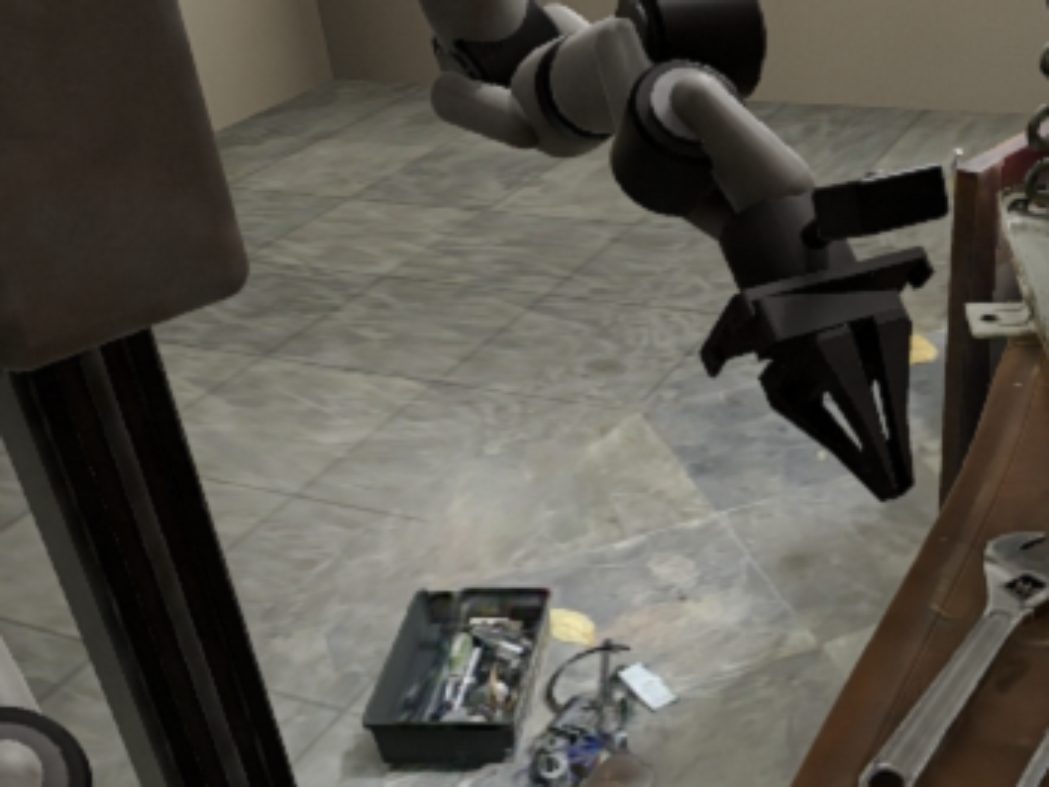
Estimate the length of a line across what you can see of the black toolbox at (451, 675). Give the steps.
True span ≈ 22.1 cm
Endpoints: (380, 675), (540, 675)
Apparent span = 540 − 380 = 160 px
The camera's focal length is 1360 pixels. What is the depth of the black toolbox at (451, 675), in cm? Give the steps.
Distance = focal length × true span / apparent span = 1360 × 22.1 / 160 = 187.9 cm
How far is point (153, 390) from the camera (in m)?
0.975
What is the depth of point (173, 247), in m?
0.832
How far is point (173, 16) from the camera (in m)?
0.790
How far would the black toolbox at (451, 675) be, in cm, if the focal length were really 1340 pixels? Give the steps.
Distance = focal length × true span / apparent span = 1340 × 22.1 / 160 = 185.1 cm
